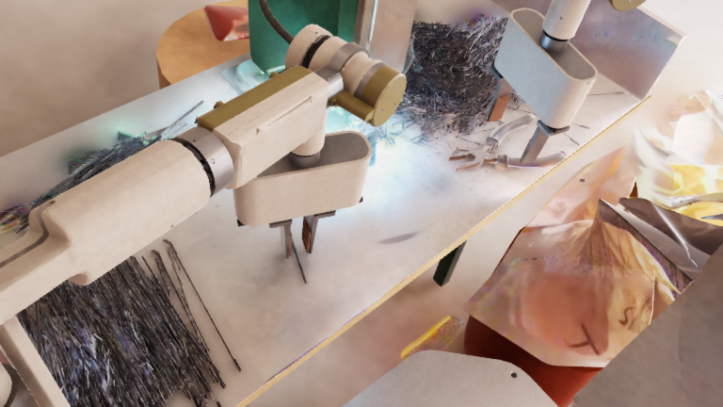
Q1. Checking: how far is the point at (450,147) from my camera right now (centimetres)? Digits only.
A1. 94

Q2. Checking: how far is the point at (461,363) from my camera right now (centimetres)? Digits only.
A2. 110

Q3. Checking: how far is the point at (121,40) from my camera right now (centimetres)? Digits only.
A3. 165

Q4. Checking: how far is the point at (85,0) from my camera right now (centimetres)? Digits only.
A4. 151

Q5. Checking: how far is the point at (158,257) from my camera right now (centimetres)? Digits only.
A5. 76

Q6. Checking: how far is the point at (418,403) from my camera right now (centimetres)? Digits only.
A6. 105

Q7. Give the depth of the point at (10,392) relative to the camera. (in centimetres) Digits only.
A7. 31

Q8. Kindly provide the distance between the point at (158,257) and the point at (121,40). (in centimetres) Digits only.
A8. 110

